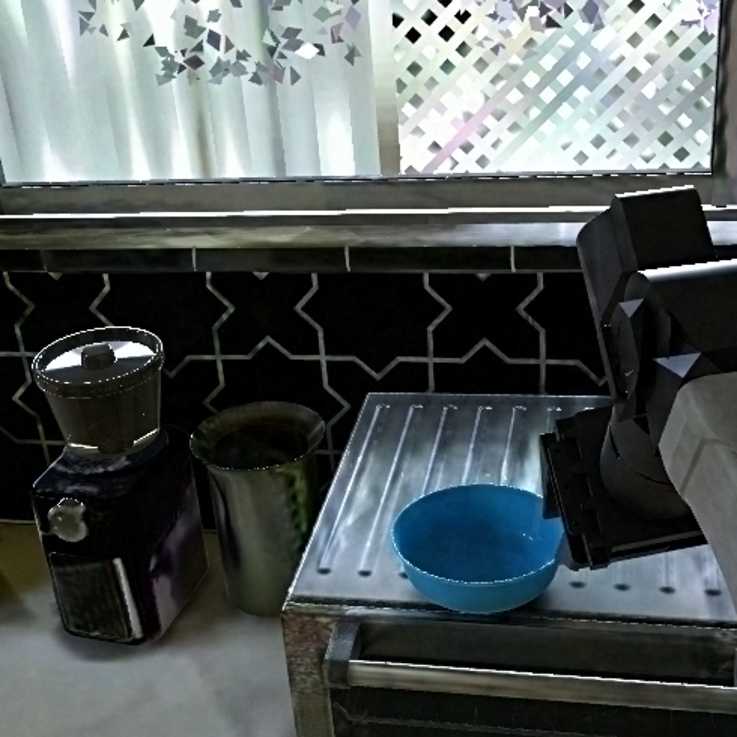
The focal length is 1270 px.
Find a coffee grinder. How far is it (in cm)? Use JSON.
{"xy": [104, 537], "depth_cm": 117.0}
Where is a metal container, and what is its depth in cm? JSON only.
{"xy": [251, 540], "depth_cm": 120.9}
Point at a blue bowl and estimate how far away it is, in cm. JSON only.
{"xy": [501, 530], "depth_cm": 88.3}
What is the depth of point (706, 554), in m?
0.853
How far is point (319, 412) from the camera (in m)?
1.289
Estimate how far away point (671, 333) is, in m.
0.482
